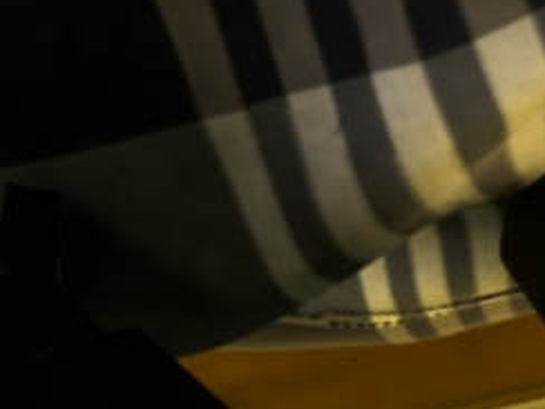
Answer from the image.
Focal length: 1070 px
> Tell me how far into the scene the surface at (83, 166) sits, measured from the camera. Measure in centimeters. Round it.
14 cm
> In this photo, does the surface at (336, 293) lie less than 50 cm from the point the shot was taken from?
yes
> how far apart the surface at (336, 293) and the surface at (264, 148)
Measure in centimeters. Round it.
11 cm
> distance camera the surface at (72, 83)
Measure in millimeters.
129 mm
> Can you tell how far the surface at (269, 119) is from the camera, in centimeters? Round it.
13 cm
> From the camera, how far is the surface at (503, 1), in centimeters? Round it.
11 cm
